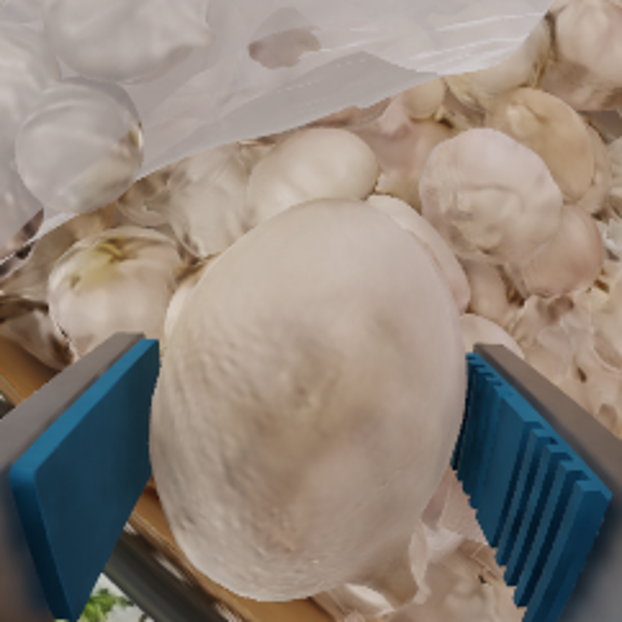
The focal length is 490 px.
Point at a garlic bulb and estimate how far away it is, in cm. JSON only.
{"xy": [314, 440], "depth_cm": 5.8}
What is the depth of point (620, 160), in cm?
17.8
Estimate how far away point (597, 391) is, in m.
0.17
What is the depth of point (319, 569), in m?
0.07
